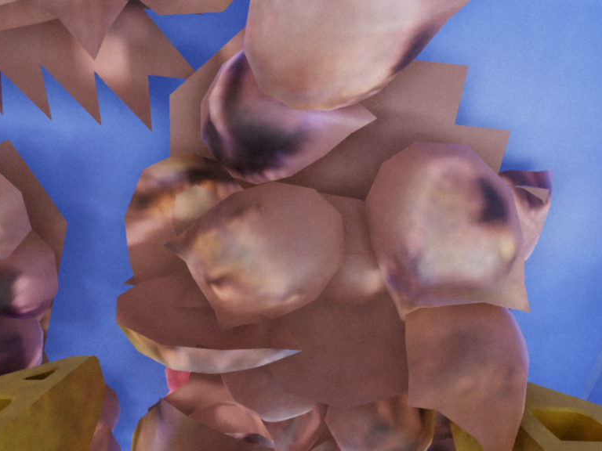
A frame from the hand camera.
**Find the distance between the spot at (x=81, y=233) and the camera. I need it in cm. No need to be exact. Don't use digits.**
ten centimetres

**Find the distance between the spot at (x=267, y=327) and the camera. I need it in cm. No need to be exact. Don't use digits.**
seven centimetres

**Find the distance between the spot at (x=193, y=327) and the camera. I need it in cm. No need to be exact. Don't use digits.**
eight centimetres

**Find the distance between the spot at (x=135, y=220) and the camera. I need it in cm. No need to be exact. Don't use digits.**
eight centimetres

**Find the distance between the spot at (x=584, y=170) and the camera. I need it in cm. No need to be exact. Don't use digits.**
nine centimetres

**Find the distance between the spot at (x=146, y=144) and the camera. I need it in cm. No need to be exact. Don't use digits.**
nine centimetres

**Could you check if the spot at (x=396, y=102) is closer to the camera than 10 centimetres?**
yep

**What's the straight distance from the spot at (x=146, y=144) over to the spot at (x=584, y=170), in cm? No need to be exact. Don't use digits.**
eleven centimetres

